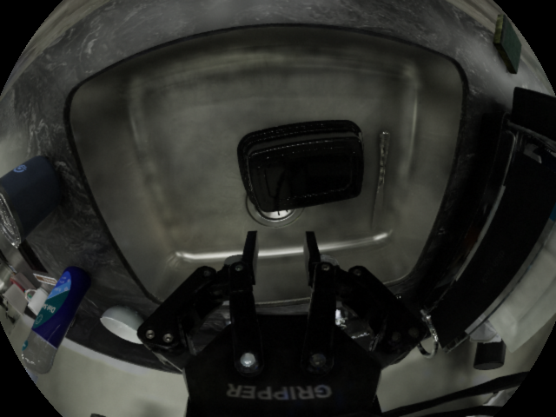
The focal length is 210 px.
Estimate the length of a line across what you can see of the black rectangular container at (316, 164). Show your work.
Actual size ≈ 14.1 cm
Edges: (296, 123), (309, 206)
Size in the image = √((309 − 296)² + (206 − 123)²) = 84 px
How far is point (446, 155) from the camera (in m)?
0.243
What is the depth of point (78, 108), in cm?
16.0
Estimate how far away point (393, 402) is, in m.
0.229
